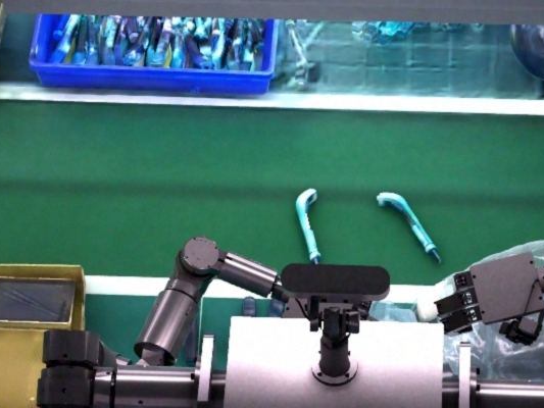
**Question:** How far is the point at column 295, row 372 from me, looking through this camera?
**Answer:** 3.6 metres

**Question:** How far is the dark grey tray at column 49, row 297 from me, looking through this camera?
**Answer:** 4.3 metres

**Question:** How far is the point at column 180, row 82 from me, looking through this camera?
**Answer:** 4.6 metres

**Question:** How far is the point at column 108, row 46 from me, looking through this camera?
**Answer:** 4.7 metres

